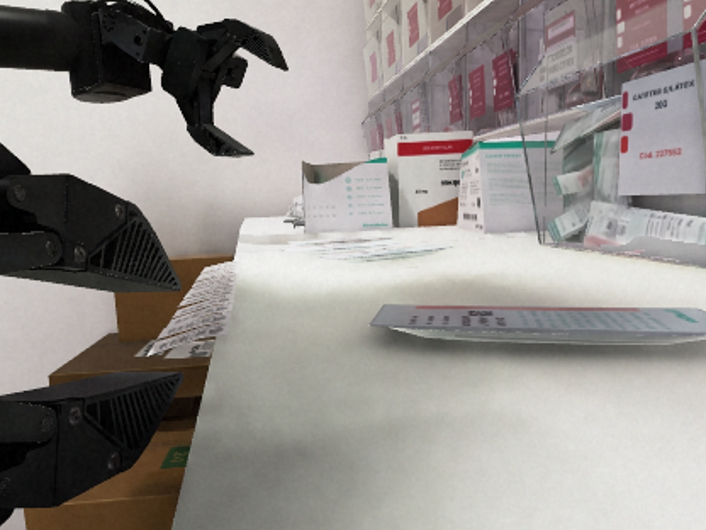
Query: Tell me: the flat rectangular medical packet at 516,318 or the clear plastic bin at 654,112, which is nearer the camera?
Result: flat rectangular medical packet
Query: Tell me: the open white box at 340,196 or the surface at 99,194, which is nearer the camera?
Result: surface at 99,194
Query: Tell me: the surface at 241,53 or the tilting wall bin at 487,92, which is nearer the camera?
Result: tilting wall bin at 487,92
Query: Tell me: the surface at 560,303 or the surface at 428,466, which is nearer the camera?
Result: surface at 428,466
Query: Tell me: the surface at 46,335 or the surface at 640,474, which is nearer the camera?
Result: surface at 640,474
